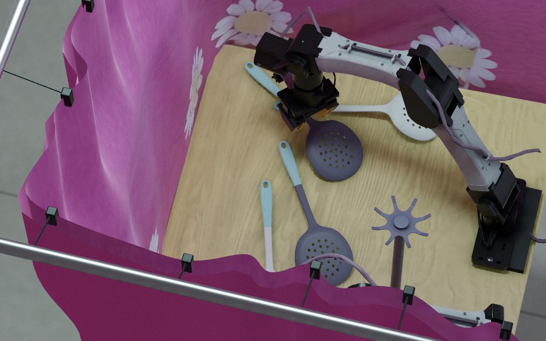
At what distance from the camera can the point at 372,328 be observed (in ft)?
8.748

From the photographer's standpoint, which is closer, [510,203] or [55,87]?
[510,203]

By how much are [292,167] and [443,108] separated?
44.5cm

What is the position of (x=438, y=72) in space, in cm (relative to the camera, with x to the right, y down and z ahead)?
(29.3, -17.5, 373.2)

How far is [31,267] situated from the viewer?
483.0 cm

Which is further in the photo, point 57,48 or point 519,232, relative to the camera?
point 57,48

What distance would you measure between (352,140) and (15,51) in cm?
131.8

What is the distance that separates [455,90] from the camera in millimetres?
3764

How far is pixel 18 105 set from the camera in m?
5.050

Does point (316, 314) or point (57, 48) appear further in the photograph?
point (57, 48)

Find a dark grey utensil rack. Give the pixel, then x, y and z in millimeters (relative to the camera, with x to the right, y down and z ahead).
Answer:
[396,226], at (209, 95, 3560)

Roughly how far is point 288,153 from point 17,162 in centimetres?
107.5

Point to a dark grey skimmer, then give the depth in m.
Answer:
(314, 159), 4.068 m

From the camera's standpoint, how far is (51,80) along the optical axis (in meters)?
5.085

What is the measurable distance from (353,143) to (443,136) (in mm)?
324

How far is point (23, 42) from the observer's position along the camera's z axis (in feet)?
16.867

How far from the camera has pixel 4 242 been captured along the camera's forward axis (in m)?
2.733

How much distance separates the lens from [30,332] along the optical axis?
474.8 centimetres

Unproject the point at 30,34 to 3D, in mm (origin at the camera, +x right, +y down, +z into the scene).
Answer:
(-596, -333, 5152)
